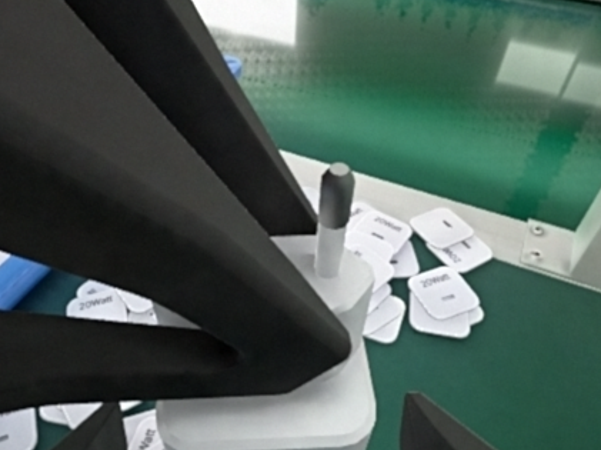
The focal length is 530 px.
1. How much reach is still needed along the approach axis to get level with the face plate at pixel (440, 286)?
(A) 0.26 m
(B) 0.17 m
B
2. On which side, left or right, of the fingers is the face plate at pixel (440, 286)?
(A) right
(B) left
A
3. The spot at pixel (503, 267), left or right of the fingertips, and how much?
(A) 0.15 m left
(B) 0.15 m right
B
4. how far forward along the gripper's axis is the spot at pixel (503, 267) relative to the finger tips
(A) 0.19 m
(B) 0.34 m
A
